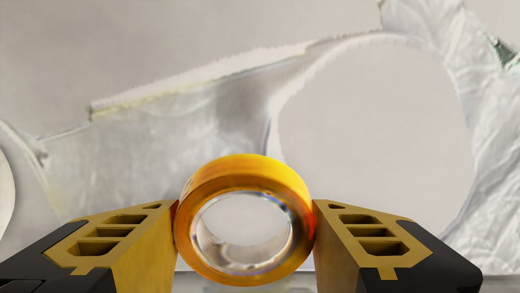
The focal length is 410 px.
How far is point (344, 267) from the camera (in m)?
0.101
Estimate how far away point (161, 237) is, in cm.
12.5
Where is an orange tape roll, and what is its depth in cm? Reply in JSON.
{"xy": [212, 267], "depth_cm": 14.5}
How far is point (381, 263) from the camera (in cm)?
9.0
